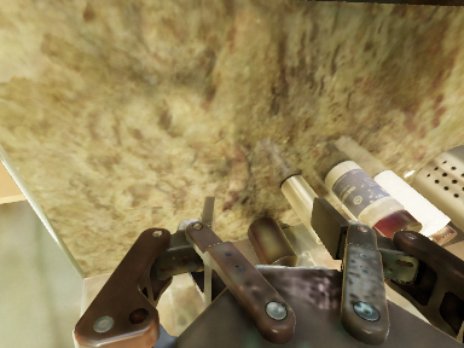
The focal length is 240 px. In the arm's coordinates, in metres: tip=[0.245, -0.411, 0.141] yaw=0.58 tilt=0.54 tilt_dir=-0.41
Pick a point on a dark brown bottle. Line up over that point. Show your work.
Dark brown bottle: at (265, 238)
Going straight down, the gripper lands at: (224, 139)
Gap right in the picture ≈ 0.048 m
Gap up in the picture ≈ -0.145 m
Picture right, in the arm's axes = (cos(yaw), sin(yaw)) = (cos(0.58), sin(0.58)) = (0.836, 0.548)
Picture up, in the arm's axes = (-sin(yaw), cos(yaw)) = (-0.548, 0.836)
Move = gap right * picture right + gap up * picture up = 0.048 * (0.836, 0.548) + (-0.145) * (-0.548, 0.836) = (0.120, -0.095) m
New position = tip + move = (0.245, -0.411) + (0.120, -0.095) = (0.365, -0.506) m
Length of the move = sqrt(0.120^2 + (-0.095)^2) = 0.153 m
Lined up to begin with (within 0.02 m)? 0.153 >= 0.02, so no
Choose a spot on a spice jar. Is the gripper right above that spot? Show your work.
Spice jar: at (344, 186)
Going straight down, the gripper lands at: (224, 139)
Gap right in the picture ≈ 0.143 m
Gap up in the picture ≈ -0.078 m
Picture right, in the arm's axes = (cos(yaw), sin(yaw)) = (cos(0.58), sin(0.58)) = (0.836, 0.548)
Picture up, in the arm's axes = (-sin(yaw), cos(yaw)) = (-0.548, 0.836)
Move = gap right * picture right + gap up * picture up = 0.143 * (0.836, 0.548) + (-0.078) * (-0.548, 0.836) = (0.162, 0.013) m
New position = tip + move = (0.245, -0.411) + (0.162, 0.013) = (0.407, -0.398) m
Length of the move = sqrt(0.162^2 + 0.013^2) = 0.163 m
Lined up (within 0.02 m)? 0.163 >= 0.02, so no
